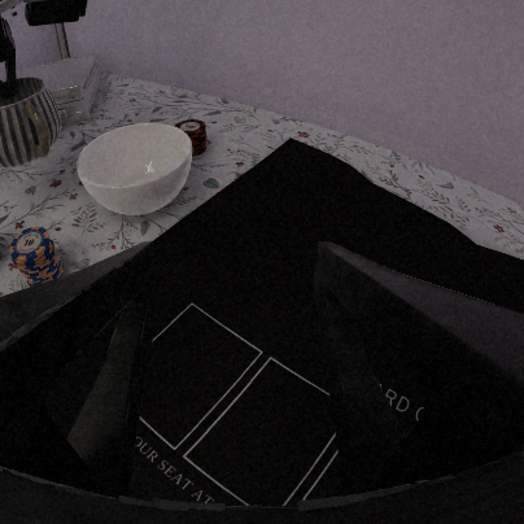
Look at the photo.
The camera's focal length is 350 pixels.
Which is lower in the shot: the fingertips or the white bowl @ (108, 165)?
the fingertips
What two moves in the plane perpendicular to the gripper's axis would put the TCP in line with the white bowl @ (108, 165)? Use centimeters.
14.8 centimeters left / 7.2 centimeters down
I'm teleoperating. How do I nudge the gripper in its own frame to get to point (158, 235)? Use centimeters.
7.7 centimeters left / 11.9 centimeters down / 21.3 centimeters forward
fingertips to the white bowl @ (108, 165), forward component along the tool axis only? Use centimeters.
28.9 centimeters
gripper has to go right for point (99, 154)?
nope
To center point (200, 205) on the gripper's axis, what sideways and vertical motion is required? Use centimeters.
3.8 centimeters left / 10.4 centimeters down
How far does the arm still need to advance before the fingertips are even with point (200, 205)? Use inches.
9.8 inches
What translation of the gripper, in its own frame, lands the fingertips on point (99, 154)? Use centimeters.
15.6 centimeters left / 5.7 centimeters down / 28.4 centimeters forward
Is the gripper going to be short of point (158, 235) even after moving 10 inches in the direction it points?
nope
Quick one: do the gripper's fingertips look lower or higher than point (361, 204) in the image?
lower
